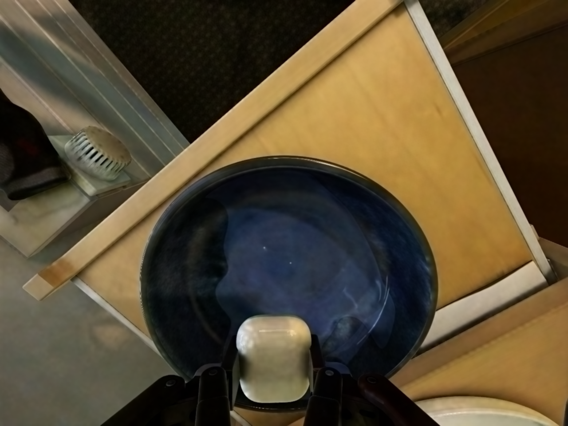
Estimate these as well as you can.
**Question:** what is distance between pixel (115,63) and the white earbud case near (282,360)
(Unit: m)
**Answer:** It's about 0.758 m.

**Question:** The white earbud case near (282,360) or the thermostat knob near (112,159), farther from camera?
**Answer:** The more distant is the thermostat knob.

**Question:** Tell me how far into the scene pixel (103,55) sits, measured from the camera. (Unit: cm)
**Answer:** About 57.5 cm from the camera.

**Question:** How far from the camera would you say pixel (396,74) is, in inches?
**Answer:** Approximately 6.9 in.

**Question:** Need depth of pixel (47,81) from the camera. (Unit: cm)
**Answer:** About 35.8 cm.

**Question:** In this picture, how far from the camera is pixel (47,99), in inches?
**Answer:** About 13.3 in from the camera.

